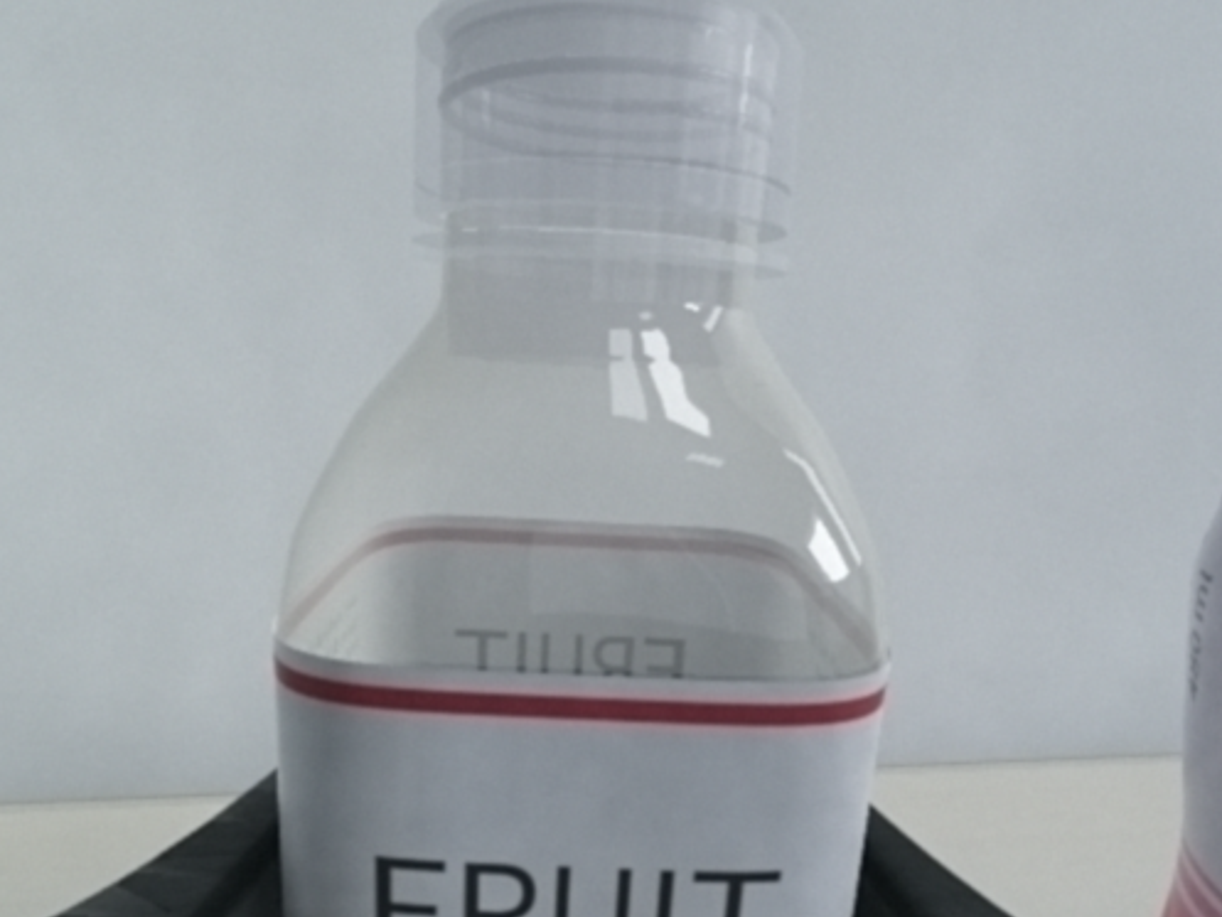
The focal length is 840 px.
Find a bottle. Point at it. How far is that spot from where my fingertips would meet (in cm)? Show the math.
Where the fingertips would meet: pixel (567, 815), depth ≈ 11.8 cm
Bottle: pixel (566, 915), depth ≈ 7.7 cm
Ahead = object depth - fingertip depth = 7.7 - 11.8 = -4.1 cm
Right of the fingertips ≈ 0.1 cm
Down from the fingertips ≈ -0.3 cm
Distance = √(ahead² + right² + down²) = √((-4.1)² + 0.1² + (-0.3)²) = 4.1 cm
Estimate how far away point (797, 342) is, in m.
0.271
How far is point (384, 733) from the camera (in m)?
0.073
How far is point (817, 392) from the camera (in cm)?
27.7
